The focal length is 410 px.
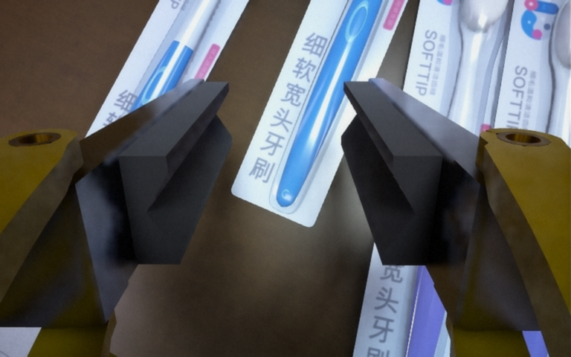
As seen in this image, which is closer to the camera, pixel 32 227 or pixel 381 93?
pixel 32 227

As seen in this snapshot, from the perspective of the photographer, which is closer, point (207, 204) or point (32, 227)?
point (32, 227)

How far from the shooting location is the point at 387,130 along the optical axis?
7.6 centimetres

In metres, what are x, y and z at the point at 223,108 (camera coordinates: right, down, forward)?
(-0.029, -0.033, 0.194)

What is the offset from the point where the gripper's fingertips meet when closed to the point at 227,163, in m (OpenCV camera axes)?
(-0.027, 0.013, 0.062)

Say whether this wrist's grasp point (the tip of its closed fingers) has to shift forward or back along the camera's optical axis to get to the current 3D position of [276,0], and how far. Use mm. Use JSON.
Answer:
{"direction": "forward", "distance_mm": 67}

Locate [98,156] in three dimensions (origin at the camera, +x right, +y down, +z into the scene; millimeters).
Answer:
(-28, -3, 61)

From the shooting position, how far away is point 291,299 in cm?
18.1

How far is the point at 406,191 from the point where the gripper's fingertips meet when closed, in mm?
70

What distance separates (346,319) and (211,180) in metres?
0.108

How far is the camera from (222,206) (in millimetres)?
189

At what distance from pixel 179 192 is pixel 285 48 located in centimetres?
13.0

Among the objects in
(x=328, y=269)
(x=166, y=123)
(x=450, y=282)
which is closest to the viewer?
(x=450, y=282)

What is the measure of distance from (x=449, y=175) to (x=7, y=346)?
3.997 feet

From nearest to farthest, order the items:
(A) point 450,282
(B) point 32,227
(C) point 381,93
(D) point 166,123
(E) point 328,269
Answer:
(B) point 32,227 < (A) point 450,282 < (D) point 166,123 < (C) point 381,93 < (E) point 328,269

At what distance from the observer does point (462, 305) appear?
5.7cm

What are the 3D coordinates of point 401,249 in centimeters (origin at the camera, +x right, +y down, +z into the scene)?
(2.0, 1.2, 6.9)

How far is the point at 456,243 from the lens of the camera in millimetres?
58

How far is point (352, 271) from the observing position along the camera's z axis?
0.179 metres

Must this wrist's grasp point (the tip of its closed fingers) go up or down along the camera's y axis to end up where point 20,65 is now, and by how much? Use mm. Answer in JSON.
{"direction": "up", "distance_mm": 37}

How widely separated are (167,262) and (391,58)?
15.1 cm

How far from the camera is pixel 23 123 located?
0.207m

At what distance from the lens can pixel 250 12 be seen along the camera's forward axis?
197 millimetres

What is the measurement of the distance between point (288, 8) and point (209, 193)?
131mm

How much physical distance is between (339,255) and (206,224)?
0.062 m

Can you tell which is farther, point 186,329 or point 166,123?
point 186,329

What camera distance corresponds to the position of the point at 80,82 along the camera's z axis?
205mm
